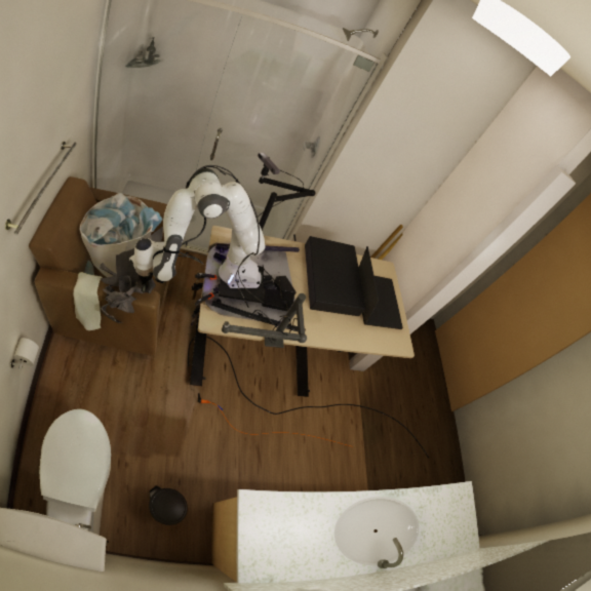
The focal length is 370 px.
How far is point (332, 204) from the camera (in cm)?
238.4
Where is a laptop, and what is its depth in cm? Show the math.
Position in the image: (385, 308)
Endpoints: (366, 246), (383, 327)
Size in pixels = sqrt((383 - 366)^2 + (327 - 246)^2) = 83 px
Physical size ≈ 46.9 cm
Distance from the camera = focal length * physical size / size in pixels = 370 * 46.9 / 83 = 209.1 cm
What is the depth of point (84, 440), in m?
1.482
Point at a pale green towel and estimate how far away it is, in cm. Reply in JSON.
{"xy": [81, 298], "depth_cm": 165.8}
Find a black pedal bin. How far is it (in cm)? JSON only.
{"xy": [170, 510], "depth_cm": 158.6}
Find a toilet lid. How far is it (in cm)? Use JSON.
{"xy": [76, 465], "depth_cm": 139.6}
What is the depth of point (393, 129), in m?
1.922
